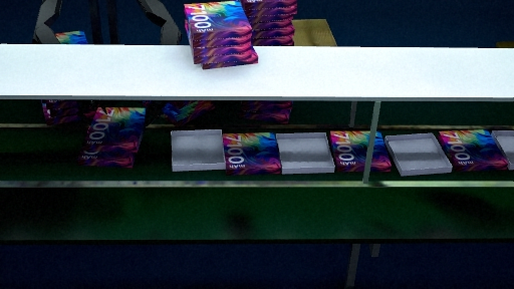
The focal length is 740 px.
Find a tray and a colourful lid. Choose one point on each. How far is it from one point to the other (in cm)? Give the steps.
Tray: pixel (414, 158), depth ≈ 367.2 cm
Colourful lid: pixel (476, 150), depth ≈ 368.7 cm
Offset in the image plane ≈ 31.5 cm
Depth offset = 368.7 − 367.2 = 1.5 cm
Straight-line distance = √(offset in the image plane² + depth offset²) = √(31.5² + 1.5²) = 31.5 cm
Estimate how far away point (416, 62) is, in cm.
344.3
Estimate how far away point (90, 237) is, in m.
3.134
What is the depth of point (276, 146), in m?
3.717
